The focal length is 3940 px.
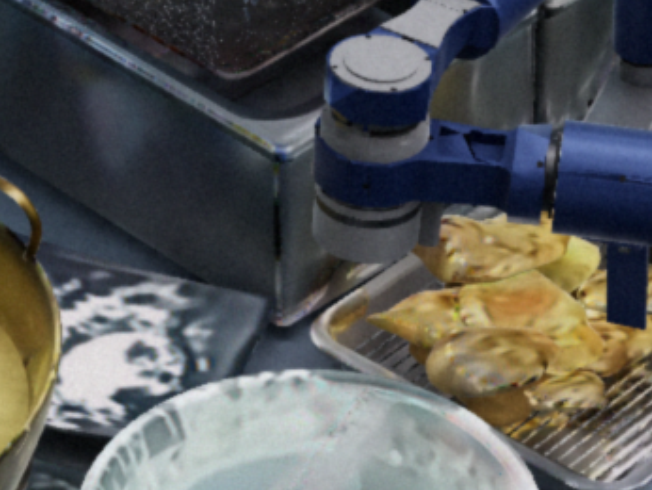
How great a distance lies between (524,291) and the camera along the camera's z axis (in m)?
2.74

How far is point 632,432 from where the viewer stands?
275.6cm

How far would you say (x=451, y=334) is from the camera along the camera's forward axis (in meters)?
2.72

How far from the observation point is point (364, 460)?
8.650 feet

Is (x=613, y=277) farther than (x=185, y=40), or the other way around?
(x=185, y=40)

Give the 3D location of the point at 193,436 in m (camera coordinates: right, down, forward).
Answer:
(-0.088, 0.127, 2.610)

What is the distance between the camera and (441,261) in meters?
2.77

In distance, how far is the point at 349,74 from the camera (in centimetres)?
222.8

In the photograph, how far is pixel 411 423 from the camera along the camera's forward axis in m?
2.61

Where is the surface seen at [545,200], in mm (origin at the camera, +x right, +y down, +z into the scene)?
(126, -25, 2256)

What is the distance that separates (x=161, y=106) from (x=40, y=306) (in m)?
0.30

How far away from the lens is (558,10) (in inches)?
113.93

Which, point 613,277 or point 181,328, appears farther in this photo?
point 181,328

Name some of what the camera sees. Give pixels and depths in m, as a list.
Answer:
- golden fried fritters (505, 300): 2.738 m

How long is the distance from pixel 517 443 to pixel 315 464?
5.49 inches

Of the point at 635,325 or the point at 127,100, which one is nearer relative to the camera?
the point at 635,325

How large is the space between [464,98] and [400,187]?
0.62 metres

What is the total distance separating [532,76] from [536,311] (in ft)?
0.86
